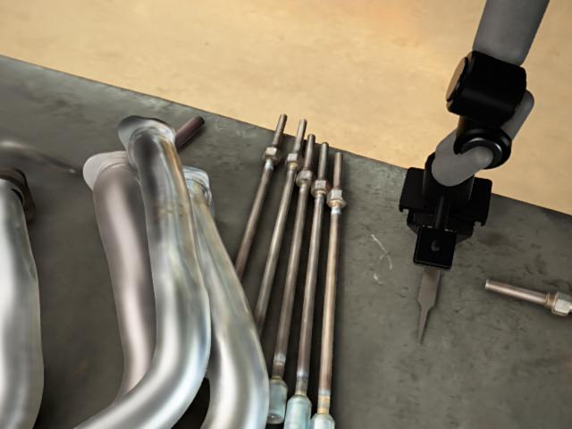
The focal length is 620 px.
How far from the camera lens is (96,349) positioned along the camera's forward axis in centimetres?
75.5

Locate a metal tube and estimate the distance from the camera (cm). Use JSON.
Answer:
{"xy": [559, 305], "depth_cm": 72.2}

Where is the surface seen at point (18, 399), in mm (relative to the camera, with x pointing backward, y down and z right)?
(-648, 194, -281)

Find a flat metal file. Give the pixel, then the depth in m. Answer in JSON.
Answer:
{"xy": [427, 303], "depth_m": 0.756}

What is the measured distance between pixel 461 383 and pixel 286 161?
396mm

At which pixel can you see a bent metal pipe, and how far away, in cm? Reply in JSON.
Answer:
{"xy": [190, 309], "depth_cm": 61.4}

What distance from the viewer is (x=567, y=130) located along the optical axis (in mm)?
2223

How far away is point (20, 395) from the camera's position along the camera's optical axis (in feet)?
2.131

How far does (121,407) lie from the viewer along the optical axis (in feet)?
1.913

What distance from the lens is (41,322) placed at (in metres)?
0.786

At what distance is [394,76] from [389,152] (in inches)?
17.09

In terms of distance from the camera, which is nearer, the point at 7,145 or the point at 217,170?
the point at 217,170

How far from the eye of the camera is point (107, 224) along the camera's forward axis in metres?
0.733

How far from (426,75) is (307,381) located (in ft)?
6.588

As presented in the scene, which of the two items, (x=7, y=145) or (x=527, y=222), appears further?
(x=7, y=145)

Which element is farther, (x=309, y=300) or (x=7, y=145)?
(x=7, y=145)

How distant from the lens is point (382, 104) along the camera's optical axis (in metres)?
2.386

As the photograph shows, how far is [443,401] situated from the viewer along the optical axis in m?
0.682

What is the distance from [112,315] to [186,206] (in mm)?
197

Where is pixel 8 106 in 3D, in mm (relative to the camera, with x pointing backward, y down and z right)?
(-1071, -187, -482)
